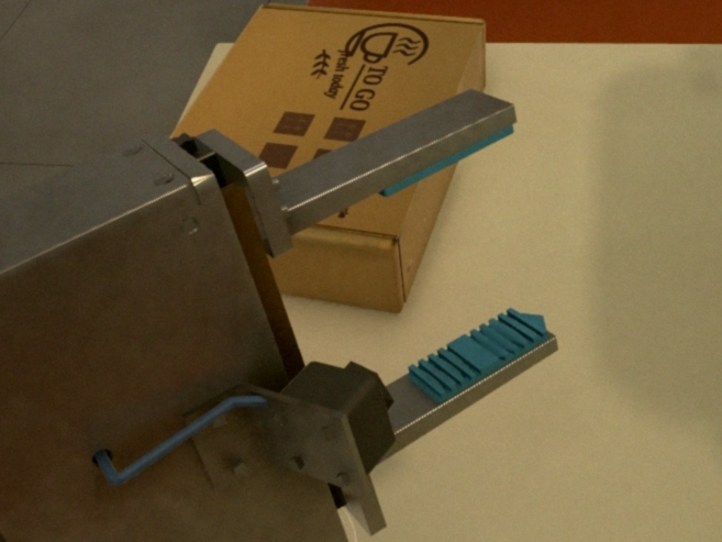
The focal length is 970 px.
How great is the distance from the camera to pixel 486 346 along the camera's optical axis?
0.330 meters

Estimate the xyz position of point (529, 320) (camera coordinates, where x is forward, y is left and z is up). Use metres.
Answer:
(0.335, -0.058, -0.017)

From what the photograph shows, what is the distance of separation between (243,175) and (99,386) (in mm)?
63

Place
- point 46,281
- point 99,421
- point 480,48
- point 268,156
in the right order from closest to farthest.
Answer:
point 46,281 → point 99,421 → point 268,156 → point 480,48

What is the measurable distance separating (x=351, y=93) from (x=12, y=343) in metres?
0.358

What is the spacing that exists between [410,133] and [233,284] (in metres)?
0.074

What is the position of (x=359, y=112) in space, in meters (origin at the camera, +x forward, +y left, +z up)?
(0.541, 0.001, 0.088)

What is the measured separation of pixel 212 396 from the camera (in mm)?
256

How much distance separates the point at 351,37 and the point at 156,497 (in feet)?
1.295

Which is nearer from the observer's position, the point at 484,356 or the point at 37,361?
the point at 37,361

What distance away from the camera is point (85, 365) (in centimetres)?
23.5

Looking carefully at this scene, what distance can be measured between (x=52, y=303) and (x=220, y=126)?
0.332 m

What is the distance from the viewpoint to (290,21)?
0.615 m

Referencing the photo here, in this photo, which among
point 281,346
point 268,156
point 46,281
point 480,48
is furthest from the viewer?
point 480,48

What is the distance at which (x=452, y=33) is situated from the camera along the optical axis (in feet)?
1.921

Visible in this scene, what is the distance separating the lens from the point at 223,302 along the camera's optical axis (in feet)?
0.812

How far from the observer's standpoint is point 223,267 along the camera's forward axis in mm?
244

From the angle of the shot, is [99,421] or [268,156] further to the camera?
[268,156]

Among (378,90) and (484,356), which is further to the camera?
(378,90)

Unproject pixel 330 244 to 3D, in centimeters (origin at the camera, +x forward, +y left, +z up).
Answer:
(47.7, 1.5, 1.3)

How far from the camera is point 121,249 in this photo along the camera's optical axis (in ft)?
0.749

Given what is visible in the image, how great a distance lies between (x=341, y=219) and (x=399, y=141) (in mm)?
203

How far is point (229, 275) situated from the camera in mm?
245
